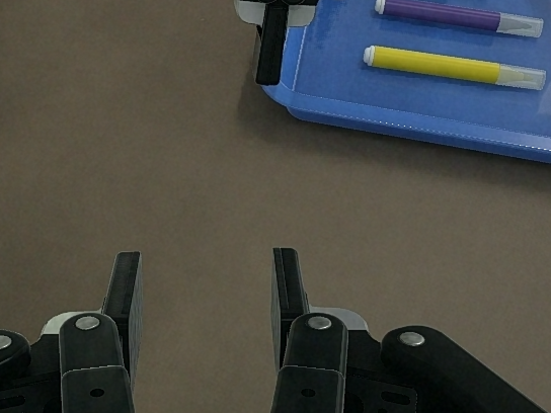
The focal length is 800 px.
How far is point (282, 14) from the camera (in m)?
0.346
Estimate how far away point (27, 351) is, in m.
0.159
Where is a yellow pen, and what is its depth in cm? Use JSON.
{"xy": [427, 63], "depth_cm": 60.4}
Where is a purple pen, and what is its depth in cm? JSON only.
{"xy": [419, 13], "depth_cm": 65.8}
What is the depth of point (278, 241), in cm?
48.5
